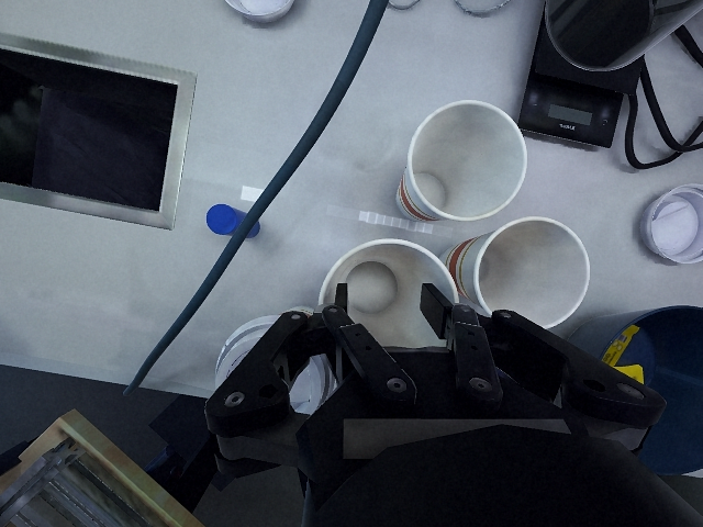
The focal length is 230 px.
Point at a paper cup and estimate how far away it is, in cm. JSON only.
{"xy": [455, 156], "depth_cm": 23.3}
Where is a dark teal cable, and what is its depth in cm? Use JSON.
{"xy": [175, 329], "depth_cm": 19.8}
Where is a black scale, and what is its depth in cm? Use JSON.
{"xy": [555, 102], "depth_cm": 27.0}
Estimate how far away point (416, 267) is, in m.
0.18
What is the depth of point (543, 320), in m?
0.19
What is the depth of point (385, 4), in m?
0.12
